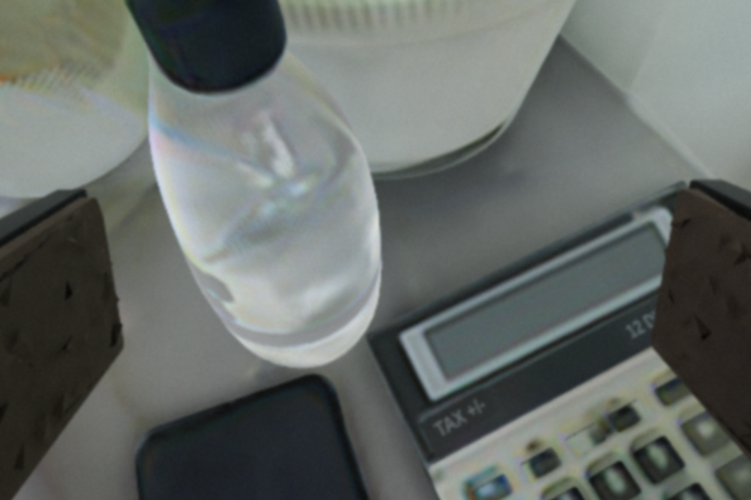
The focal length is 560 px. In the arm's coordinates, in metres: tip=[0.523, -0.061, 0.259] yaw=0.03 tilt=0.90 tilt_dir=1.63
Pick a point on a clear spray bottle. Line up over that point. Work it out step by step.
Clear spray bottle: pixel (301, 289)
Spot straight below the gripper: (392, 457)
Error right in the picture ≈ -0.025 m
Error up in the picture ≈ 0.035 m
Picture right, in the arm's axes = (cos(yaw), sin(yaw)) = (cos(0.03), sin(0.03)) = (1.000, 0.030)
Picture up, in the arm's axes = (-sin(yaw), cos(yaw)) = (-0.030, 1.000)
Move = error right × picture right + error up × picture up = -0.025 × (1.000, 0.030) + 0.035 × (-0.030, 1.000) = (-0.026, 0.034) m
New position = tip + move = (0.523, -0.061) + (-0.026, 0.034) = (0.497, -0.027) m
Length of the move = √((-0.026)² + 0.034²) = 0.043 m
Lined up to begin with (within 0.02 m)? 0.043 ≥ 0.02, so no
